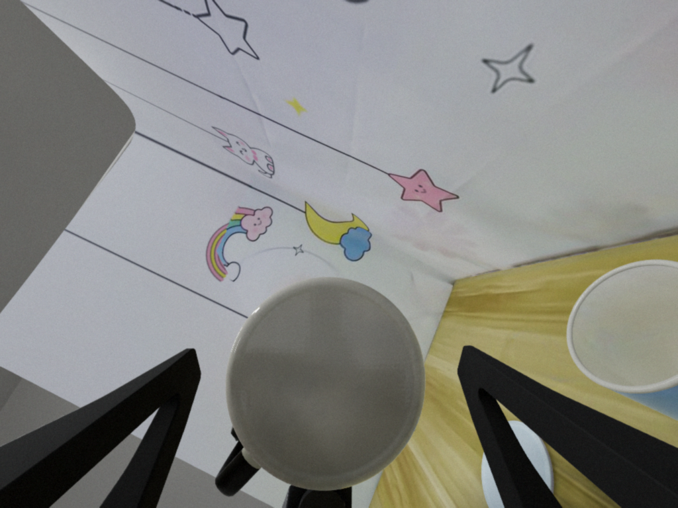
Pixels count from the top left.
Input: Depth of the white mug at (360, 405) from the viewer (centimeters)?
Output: 11.5
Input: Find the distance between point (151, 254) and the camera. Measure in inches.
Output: 26.6
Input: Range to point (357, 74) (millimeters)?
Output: 267
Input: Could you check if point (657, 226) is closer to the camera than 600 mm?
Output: Yes.
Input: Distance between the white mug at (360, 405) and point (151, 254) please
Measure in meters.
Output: 0.728
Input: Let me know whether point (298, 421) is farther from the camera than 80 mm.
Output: Yes.
